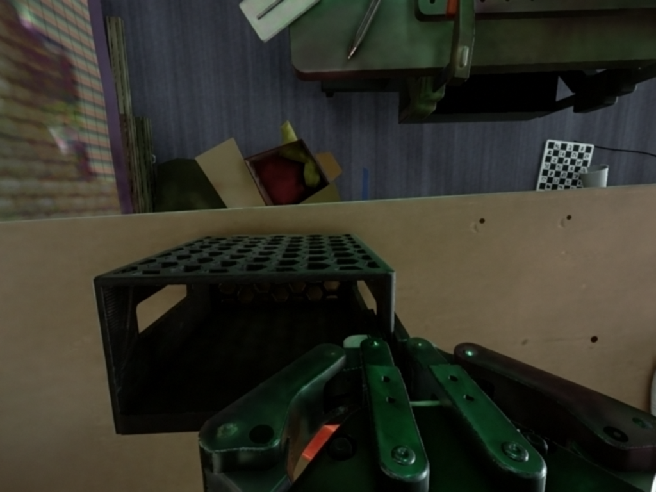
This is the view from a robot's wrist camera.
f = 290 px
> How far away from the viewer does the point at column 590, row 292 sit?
about 28.7 centimeters
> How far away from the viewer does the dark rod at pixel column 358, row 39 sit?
about 30.0 centimeters
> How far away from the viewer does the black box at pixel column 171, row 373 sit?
about 17.1 centimeters
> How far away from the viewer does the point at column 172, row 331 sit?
about 19.0 centimeters
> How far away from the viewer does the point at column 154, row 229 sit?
about 26.2 centimeters
